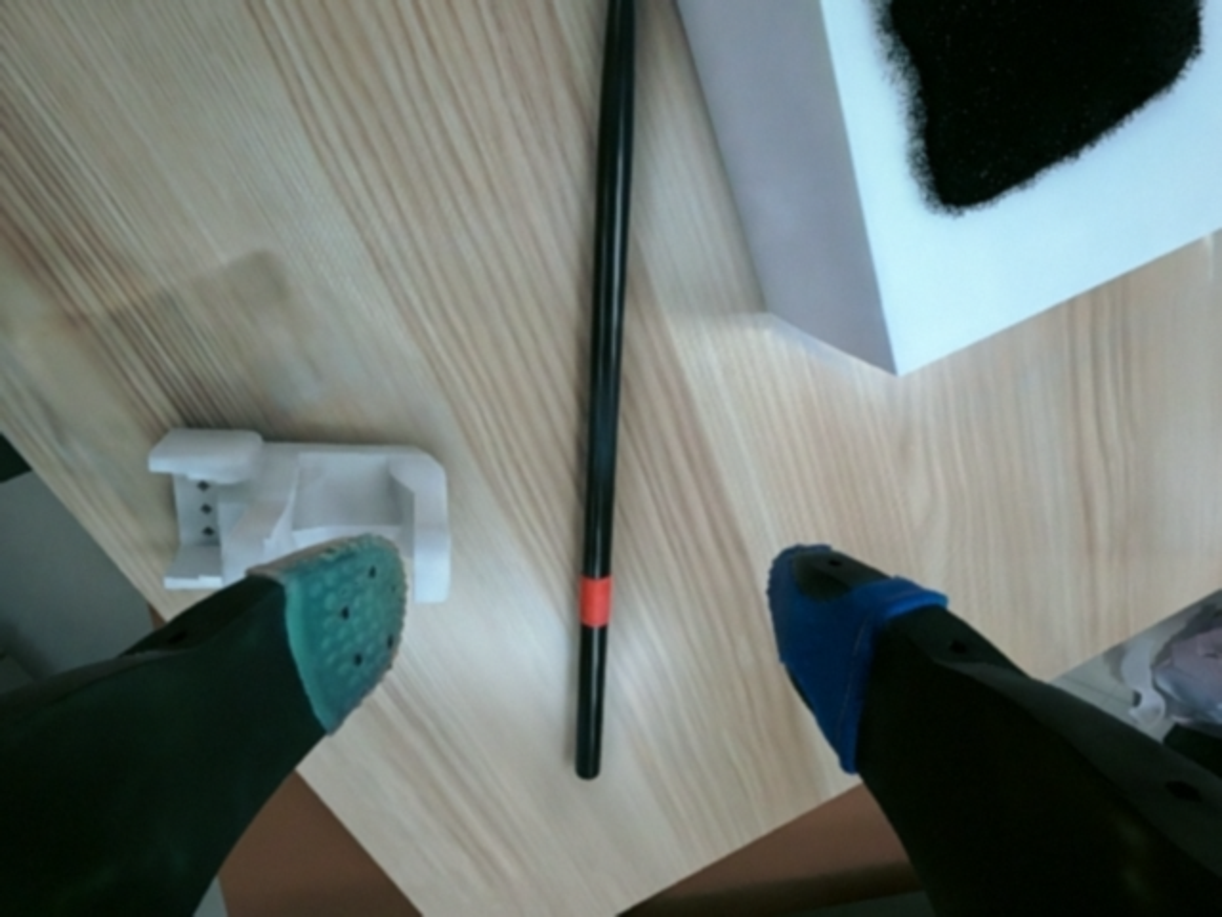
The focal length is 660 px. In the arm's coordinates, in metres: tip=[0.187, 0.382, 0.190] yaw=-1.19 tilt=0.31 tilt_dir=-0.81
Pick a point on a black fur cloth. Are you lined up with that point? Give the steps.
Black fur cloth: pixel (988, 144)
Where the gripper would land: (516, 388)
Offset right in the picture ≈ 0.104 m
Offset up in the picture ≈ 0.071 m
Picture right, in the arm's axes = (cos(yaw), sin(yaw)) = (cos(-1.19), sin(-1.19)) = (0.372, -0.928)
Picture up, in the arm's axes = (-sin(yaw), cos(yaw)) = (0.928, 0.372)
Move = offset right * picture right + offset up * picture up = 0.104 * (0.372, -0.928) + 0.071 * (0.928, 0.372) = (0.105, -0.070) m
Goal = tip + move = (0.187, 0.382) + (0.105, -0.070) = (0.292, 0.312) m
Distance to move = sqrt(0.105^2 + (-0.070)^2) = 0.126 m
Lined up (within 0.02 m)? 0.126 >= 0.02, so no
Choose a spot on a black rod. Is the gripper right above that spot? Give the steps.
Black rod: pixel (617, 113)
Where the gripper would land: (516, 388)
Offset right in the picture ≈ 0.034 m
Offset up in the picture ≈ 0.084 m
Picture right, in the arm's axes = (cos(yaw), sin(yaw)) = (cos(-1.19), sin(-1.19)) = (0.372, -0.928)
Picture up, in the arm's axes = (-sin(yaw), cos(yaw)) = (0.928, 0.372)
Move = offset right * picture right + offset up * picture up = 0.034 * (0.372, -0.928) + 0.084 * (0.928, 0.372) = (0.091, 0.000) m
Goal = tip + move = (0.187, 0.382) + (0.091, 0.000) = (0.278, 0.382) m
Distance to move = sqrt(0.091^2 + 0.000^2) = 0.091 m
Lined up (within 0.02 m)? 0.091 >= 0.02, so no
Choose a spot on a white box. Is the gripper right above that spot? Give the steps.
White box: pixel (823, 197)
Where the gripper would land: (516, 388)
Offset right in the picture ≈ 0.074 m
Offset up in the picture ≈ 0.060 m
Picture right, in the arm's axes = (cos(yaw), sin(yaw)) = (cos(-1.19), sin(-1.19)) = (0.372, -0.928)
Picture up, in the arm's axes = (-sin(yaw), cos(yaw)) = (0.928, 0.372)
Move = offset right * picture right + offset up * picture up = 0.074 * (0.372, -0.928) + 0.060 * (0.928, 0.372) = (0.083, -0.046) m
Goal = tip + move = (0.187, 0.382) + (0.083, -0.046) = (0.270, 0.336) m
Distance to move = sqrt(0.083^2 + (-0.046)^2) = 0.095 m
Lined up (within 0.02 m)? 0.095 >= 0.02, so no
